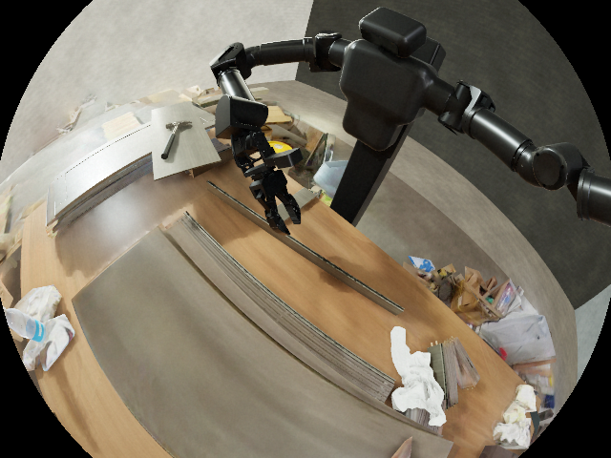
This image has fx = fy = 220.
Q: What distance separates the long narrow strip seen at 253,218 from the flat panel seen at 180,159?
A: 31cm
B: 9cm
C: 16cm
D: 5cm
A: A
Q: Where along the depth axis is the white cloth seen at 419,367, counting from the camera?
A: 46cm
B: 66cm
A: A
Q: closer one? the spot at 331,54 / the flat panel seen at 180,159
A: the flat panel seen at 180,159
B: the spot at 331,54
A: B
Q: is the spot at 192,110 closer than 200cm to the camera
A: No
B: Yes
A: B
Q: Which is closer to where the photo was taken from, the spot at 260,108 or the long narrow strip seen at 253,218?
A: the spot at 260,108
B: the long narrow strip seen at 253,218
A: A
